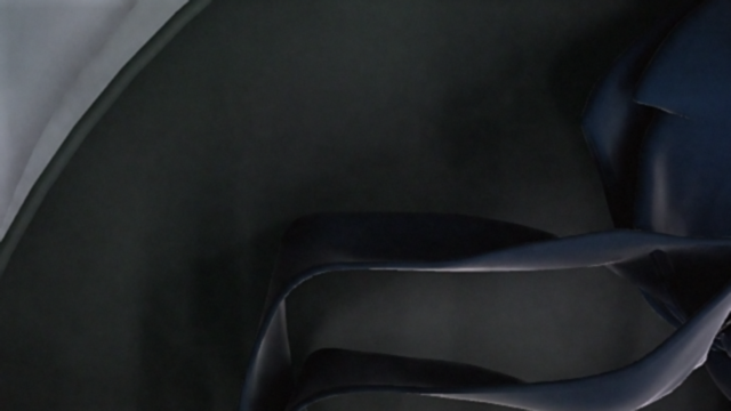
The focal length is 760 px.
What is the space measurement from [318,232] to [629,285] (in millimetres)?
57

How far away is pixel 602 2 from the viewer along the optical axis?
10.3 centimetres

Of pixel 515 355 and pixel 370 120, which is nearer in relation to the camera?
pixel 370 120

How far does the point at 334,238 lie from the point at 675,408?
0.264 feet

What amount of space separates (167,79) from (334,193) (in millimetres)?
26

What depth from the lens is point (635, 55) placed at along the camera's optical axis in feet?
0.31

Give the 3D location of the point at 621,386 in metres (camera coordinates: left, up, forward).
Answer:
(-0.029, -0.020, 0.085)

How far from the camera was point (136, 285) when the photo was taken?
0.10m

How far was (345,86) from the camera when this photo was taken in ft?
0.32

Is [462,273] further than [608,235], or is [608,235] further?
[462,273]

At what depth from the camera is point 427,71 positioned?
3.89 inches

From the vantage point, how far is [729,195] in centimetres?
10.1

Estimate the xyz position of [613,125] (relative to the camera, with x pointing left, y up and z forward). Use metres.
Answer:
(-0.030, 0.010, 0.092)

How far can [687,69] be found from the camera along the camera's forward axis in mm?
92

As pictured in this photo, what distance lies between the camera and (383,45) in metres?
0.10

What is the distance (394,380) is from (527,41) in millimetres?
48

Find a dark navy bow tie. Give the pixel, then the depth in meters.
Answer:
(648, 91), 0.090 meters
